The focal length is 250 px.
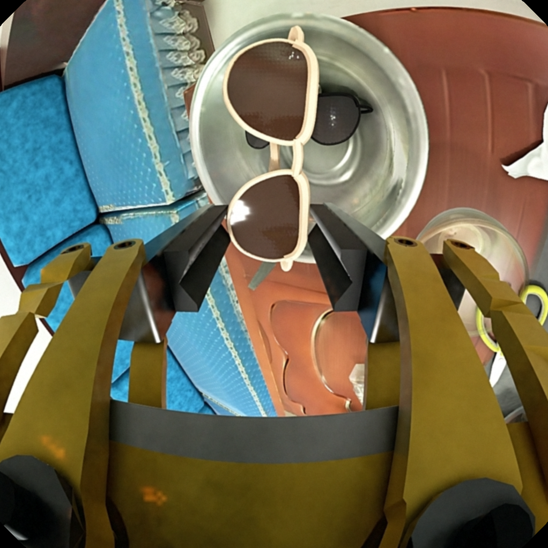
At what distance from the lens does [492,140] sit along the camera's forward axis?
140 mm

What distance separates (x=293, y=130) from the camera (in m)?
0.101

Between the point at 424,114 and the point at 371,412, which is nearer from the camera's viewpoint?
the point at 371,412

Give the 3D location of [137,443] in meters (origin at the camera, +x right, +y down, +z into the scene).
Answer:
(-0.013, 0.016, 0.018)

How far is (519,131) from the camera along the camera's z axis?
0.119 meters

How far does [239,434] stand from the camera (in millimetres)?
20

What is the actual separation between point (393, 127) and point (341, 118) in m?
0.045

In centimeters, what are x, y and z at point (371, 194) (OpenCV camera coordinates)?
(9.0, -7.3, 21.4)

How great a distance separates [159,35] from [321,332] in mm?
948

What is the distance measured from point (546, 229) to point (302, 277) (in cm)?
31.2

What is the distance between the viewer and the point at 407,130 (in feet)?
0.450

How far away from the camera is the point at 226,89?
3.51 inches

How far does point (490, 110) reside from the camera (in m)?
0.126

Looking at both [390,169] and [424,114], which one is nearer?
[424,114]

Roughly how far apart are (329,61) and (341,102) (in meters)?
0.041

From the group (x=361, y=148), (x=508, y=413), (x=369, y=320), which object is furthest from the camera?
(x=508, y=413)

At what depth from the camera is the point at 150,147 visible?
0.601m
